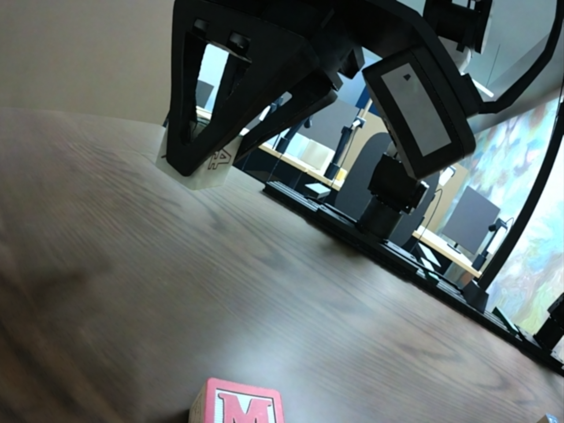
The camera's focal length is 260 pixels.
**Need depth of the spot at pixel 503,97 from the camera. Answer in a sentence.**
From the lens, the spot at pixel 503,97 is about 7.9 centimeters away.

**please estimate depth for the spot at pixel 83,257
Answer in a sentence.**
From the lens, the spot at pixel 83,257 is about 12.9 centimeters away.

**Determine whether the spot at pixel 179,159 is positioned farther from the camera than the spot at pixel 352,11. Yes or no?**
yes

**Estimate how far from the lens the spot at pixel 380,309 is. Answer in a sentence.**
Along the camera's viewing axis, the spot at pixel 380,309 is 25.4 centimeters out.

**How long would a straight line from the spot at pixel 152,208 to the spot at pixel 352,11 be? Answer in a sentence.**
The spot at pixel 152,208 and the spot at pixel 352,11 are 22.6 centimeters apart.

**Determine whether the spot at pixel 152,208 is positioned farther from the camera than the spot at pixel 310,249. Yes or no?**
no

